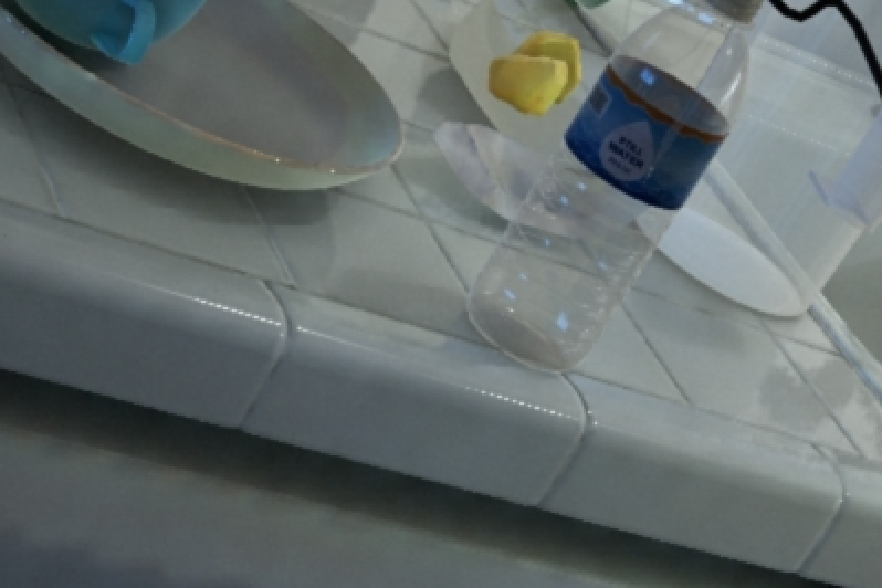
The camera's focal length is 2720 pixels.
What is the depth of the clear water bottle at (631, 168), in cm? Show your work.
Real span ≈ 6.1 cm
Endpoints: (568, 128), (684, 202)
Span in the image = √((684 − 568)² + (202 − 128)²) = 138 px
Depth = focal length × real span ÷ span in the image = 2720 × 6.1 ÷ 138 = 120.2 cm
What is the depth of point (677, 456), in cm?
124.1
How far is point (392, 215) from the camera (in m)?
1.292
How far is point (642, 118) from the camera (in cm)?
117.6
